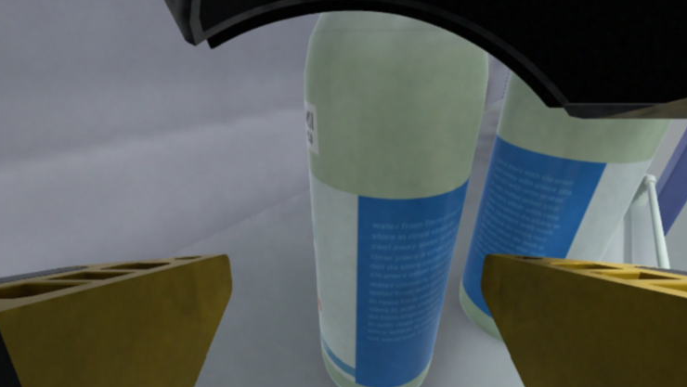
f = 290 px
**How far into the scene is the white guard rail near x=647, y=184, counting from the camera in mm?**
280 millimetres

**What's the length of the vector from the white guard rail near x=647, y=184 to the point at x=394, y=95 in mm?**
354 millimetres

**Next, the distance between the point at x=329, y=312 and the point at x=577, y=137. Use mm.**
120 millimetres

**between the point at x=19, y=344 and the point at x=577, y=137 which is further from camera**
the point at x=577, y=137

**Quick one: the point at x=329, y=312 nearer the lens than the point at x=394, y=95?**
no

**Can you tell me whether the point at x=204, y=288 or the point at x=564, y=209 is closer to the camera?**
the point at x=204, y=288

